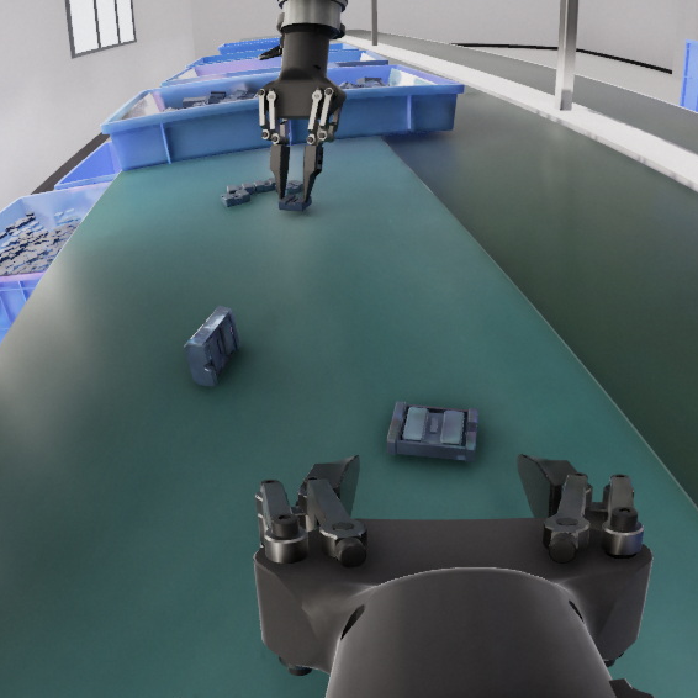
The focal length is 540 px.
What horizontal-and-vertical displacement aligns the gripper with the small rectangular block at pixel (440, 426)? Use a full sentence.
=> Getting the TCP in line with the small rectangular block at pixel (440, 426) takes 0.3 cm right and 0.4 cm up.
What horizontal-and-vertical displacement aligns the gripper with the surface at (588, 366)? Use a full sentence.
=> Getting the TCP in line with the surface at (588, 366) takes 10.6 cm right and 2.5 cm up.
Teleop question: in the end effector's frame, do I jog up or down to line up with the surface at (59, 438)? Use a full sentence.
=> For pointing at the surface at (59, 438), the required vertical shift in the end effector's frame is down.
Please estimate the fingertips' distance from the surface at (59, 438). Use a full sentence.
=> Measured at the fingertips, my distance to the surface at (59, 438) is 22.6 cm.
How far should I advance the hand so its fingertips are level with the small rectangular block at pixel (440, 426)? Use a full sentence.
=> The approach-axis offset between the TCP and the small rectangular block at pixel (440, 426) is 4.9 cm.
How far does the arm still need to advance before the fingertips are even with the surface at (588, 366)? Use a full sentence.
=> Moving straight along its axis, the tool tip reaches the level of the surface at (588, 366) after 12.5 cm.
